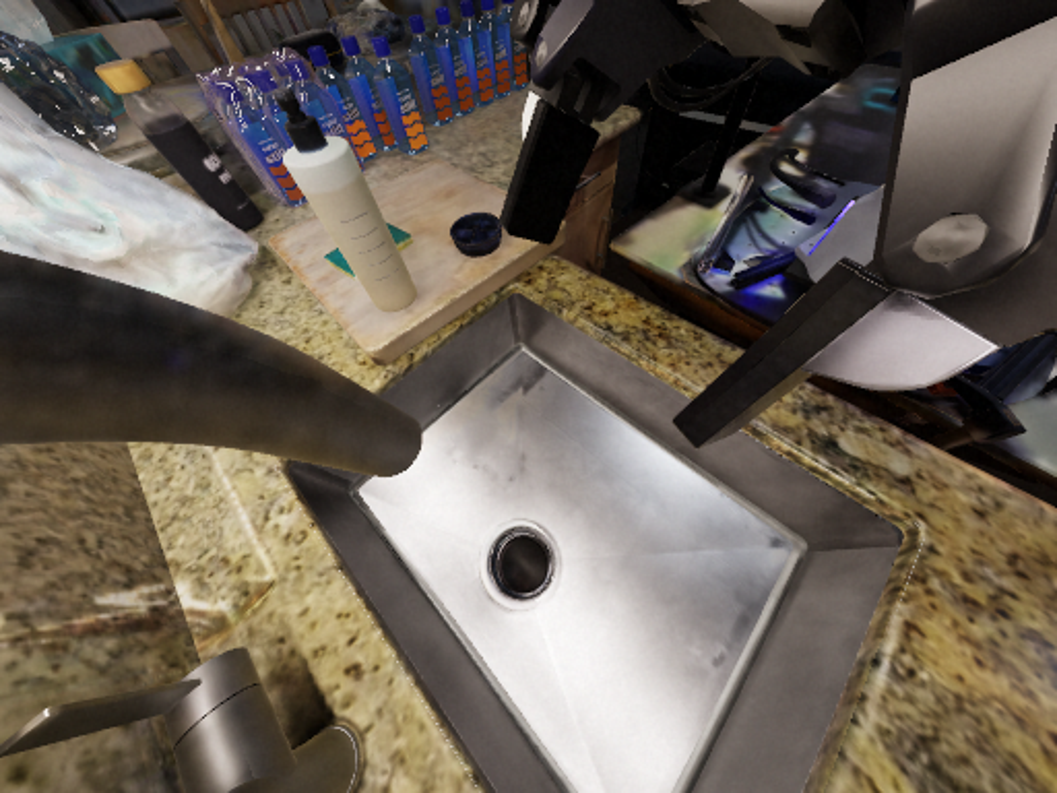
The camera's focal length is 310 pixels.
Operator: Is the white bottle at pixel [349, 211] small enough across to fit a 100 millimeters opening?
A. No
B. Yes
Robot: B
Operator: closer to camera: the water bottle at pixel [399, 120] or the black bottle at pixel [230, 203]?
A. the water bottle
B. the black bottle
Robot: B
